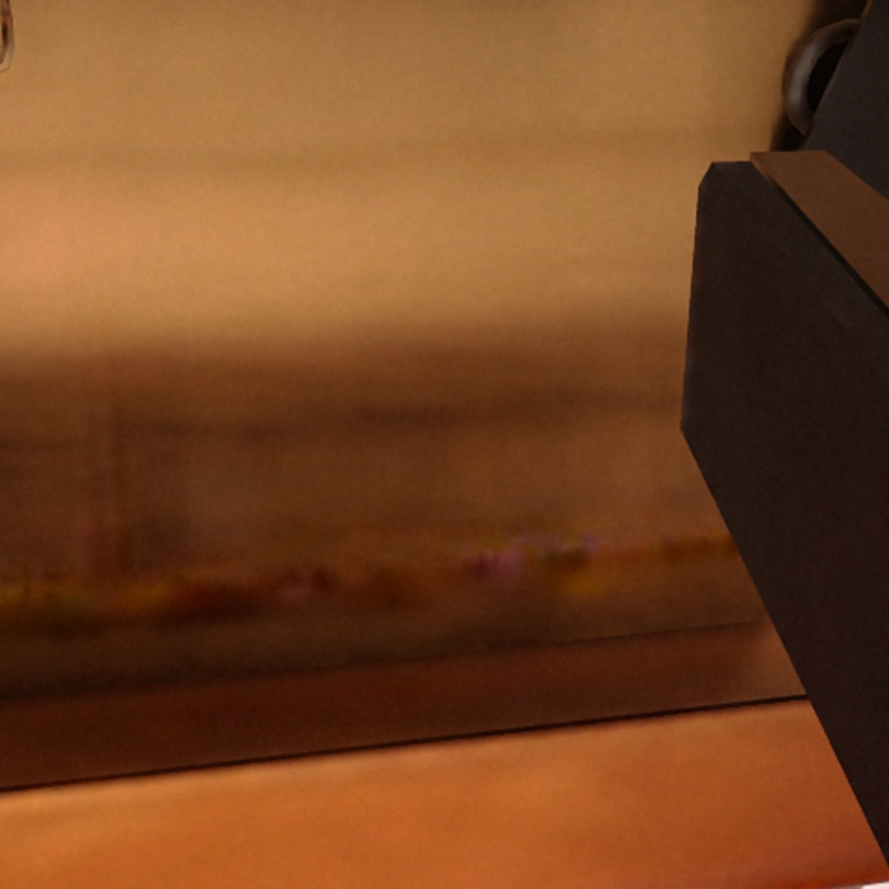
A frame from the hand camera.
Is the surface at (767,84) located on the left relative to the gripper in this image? no
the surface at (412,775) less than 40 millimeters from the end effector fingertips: no
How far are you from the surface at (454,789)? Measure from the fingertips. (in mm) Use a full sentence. The gap from the gripper tips to the surface at (454,789) is around 54 millimeters.
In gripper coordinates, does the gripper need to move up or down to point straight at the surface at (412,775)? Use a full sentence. For pointing at the surface at (412,775), the required vertical shift in the tool frame is down.
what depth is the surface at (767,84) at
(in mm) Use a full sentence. In camera coordinates, the surface at (767,84) has a depth of 182 millimeters.
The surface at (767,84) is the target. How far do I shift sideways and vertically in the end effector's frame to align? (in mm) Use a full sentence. The alignment correction needed for the surface at (767,84) in the end effector's frame is 59 millimeters right and 18 millimeters down.
